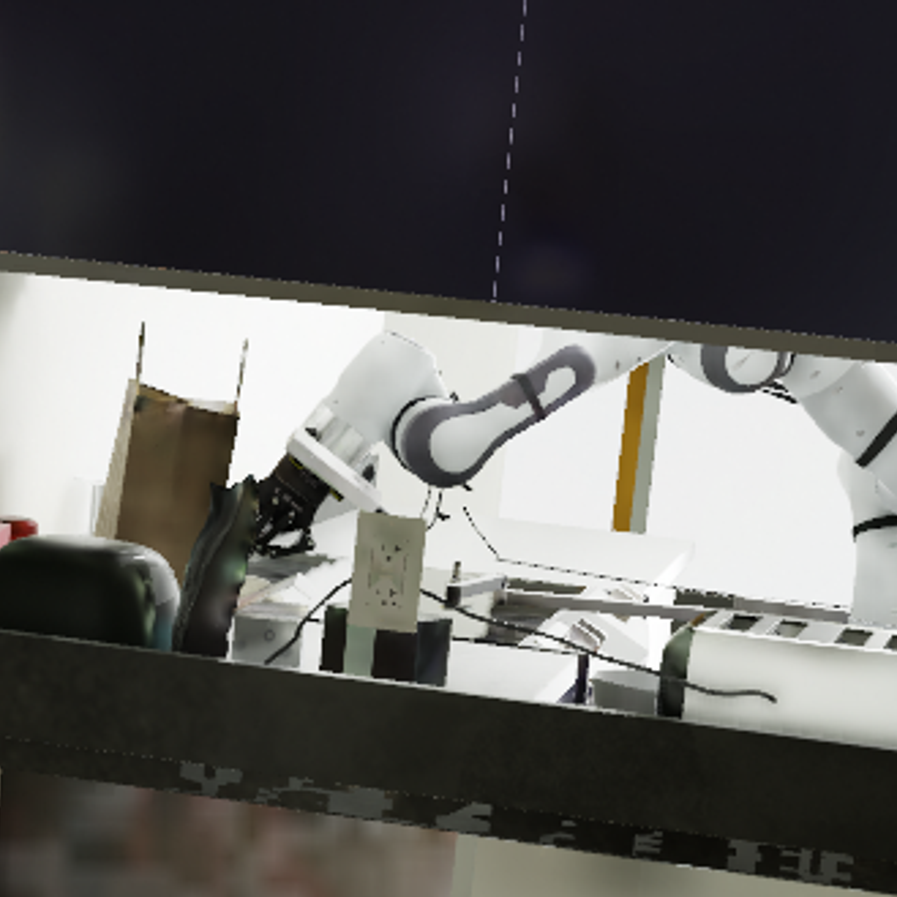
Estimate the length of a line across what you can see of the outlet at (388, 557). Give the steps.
True span: about 11.2 cm
Edges: (381, 629), (393, 515)
Span in the image = sqrt((393 - 381)^2 + (629 - 515)^2) = 115 px
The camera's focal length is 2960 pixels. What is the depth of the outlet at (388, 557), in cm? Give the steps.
Distance from the camera = focal length * true span / span in the image = 2960 * 11.2 / 115 = 288.3 cm
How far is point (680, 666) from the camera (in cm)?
285.1
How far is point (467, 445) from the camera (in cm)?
351.1
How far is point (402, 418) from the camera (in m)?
3.580
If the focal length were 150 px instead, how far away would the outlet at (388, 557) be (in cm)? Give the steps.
Distance from the camera = focal length * true span / span in the image = 150 * 11.2 / 115 = 14.6 cm
